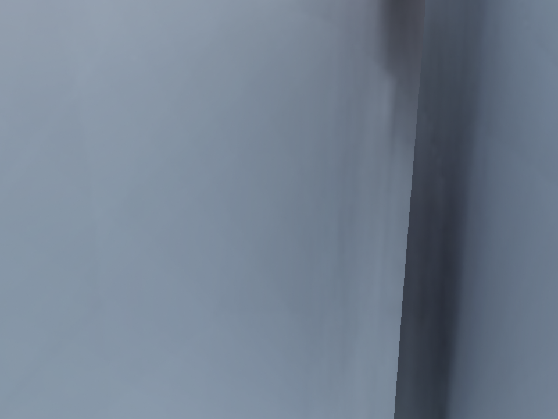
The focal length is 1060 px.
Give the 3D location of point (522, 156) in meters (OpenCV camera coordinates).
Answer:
(0.104, -0.023, 0.448)

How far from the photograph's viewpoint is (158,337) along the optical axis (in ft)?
1.677

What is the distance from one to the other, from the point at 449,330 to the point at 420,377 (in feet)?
0.113

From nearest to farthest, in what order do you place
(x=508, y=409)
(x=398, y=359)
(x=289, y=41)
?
(x=508, y=409) → (x=289, y=41) → (x=398, y=359)

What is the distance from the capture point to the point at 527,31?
442 millimetres

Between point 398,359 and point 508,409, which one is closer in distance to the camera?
point 508,409

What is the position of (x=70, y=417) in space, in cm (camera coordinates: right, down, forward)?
(-9.9, 9.9, 50.4)

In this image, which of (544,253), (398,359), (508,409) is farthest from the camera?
(398,359)

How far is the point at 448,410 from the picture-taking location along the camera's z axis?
523 mm

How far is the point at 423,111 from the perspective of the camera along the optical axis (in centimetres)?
51.2

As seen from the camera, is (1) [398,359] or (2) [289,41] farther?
(1) [398,359]

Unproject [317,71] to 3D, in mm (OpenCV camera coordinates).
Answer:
(19, -66, 509)

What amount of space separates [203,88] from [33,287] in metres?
0.119

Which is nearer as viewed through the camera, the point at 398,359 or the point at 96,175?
the point at 96,175

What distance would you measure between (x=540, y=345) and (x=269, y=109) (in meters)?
0.168

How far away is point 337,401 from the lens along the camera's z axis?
1.813 feet

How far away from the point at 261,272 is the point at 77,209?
0.098 meters

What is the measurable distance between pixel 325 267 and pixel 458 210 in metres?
0.075

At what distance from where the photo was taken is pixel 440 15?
500 mm

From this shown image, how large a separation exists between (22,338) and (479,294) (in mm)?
211

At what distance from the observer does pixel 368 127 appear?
1.708 feet

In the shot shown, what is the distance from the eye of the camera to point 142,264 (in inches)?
19.67

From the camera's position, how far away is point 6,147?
46.4 centimetres
